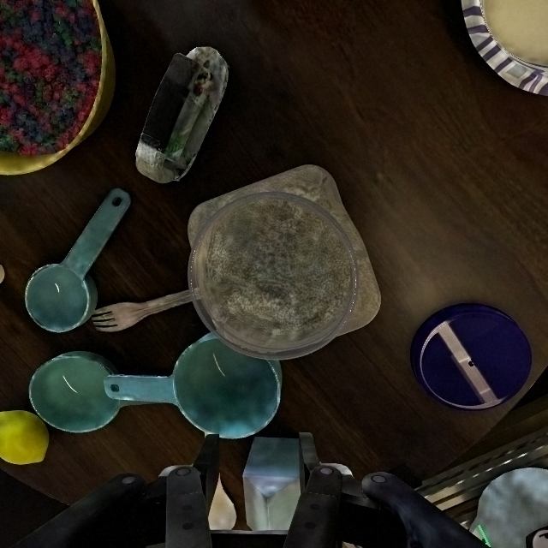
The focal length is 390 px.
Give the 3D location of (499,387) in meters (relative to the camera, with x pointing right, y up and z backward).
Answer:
(0.189, -0.095, -0.329)

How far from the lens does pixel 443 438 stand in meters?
0.36

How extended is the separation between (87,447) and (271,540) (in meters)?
0.39

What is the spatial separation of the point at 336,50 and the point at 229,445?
0.37 meters

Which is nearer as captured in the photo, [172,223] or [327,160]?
[327,160]

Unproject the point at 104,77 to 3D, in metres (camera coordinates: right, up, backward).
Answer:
(-0.118, 0.136, -0.271)

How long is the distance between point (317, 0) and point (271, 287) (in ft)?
0.76

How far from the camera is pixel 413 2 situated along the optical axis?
0.29 m

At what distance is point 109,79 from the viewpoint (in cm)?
29.4

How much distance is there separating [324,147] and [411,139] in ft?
0.23

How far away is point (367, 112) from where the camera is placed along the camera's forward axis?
12.30 inches

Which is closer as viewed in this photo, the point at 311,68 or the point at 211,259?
the point at 211,259

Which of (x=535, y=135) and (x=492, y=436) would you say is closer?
(x=535, y=135)

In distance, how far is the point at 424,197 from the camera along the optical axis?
1.050 feet

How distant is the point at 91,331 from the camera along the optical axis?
395mm

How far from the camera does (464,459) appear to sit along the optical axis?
0.63 meters

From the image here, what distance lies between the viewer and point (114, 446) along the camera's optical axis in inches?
16.61
